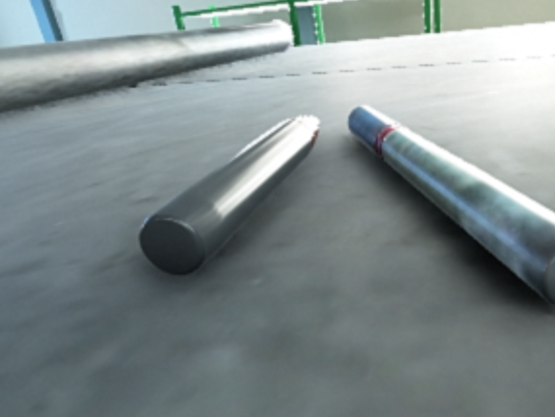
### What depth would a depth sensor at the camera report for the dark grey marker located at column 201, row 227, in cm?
10

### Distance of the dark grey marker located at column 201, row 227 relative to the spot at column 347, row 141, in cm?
11

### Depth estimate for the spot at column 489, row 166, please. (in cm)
13

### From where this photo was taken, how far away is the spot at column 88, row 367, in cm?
8

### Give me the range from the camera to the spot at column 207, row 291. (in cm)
10

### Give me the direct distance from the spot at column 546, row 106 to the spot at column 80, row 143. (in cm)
25

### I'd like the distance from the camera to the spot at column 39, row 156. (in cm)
25

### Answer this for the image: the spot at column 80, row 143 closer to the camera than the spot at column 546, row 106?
no

